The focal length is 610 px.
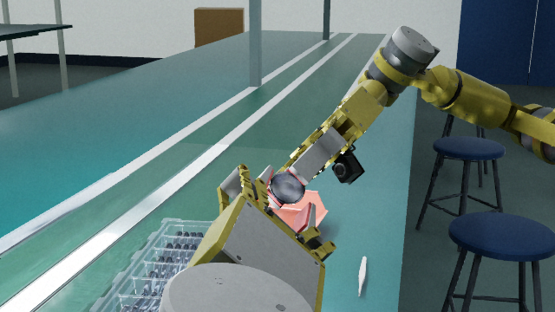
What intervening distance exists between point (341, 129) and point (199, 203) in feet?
2.07

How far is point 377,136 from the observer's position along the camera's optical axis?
5.860ft

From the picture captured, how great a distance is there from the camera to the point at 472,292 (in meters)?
1.84

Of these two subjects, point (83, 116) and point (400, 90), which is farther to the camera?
point (83, 116)

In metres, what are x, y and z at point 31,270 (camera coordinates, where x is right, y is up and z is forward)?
(-0.392, -0.183, 0.978)

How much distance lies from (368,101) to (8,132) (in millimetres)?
1394

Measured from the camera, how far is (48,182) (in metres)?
1.38

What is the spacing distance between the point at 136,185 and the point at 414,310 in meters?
1.33

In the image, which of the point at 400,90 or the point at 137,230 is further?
the point at 137,230

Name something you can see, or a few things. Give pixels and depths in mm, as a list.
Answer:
- stool (513,234): 1851 mm

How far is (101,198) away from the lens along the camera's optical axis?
4.226ft

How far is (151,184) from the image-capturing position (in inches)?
54.30

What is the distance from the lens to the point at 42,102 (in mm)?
2211

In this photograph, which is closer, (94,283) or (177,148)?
(94,283)

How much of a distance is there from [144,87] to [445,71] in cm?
178.8

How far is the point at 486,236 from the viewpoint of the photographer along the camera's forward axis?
1837mm

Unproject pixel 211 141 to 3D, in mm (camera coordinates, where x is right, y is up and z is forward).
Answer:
(-187, 40, 1727)

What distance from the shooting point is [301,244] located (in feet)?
1.61
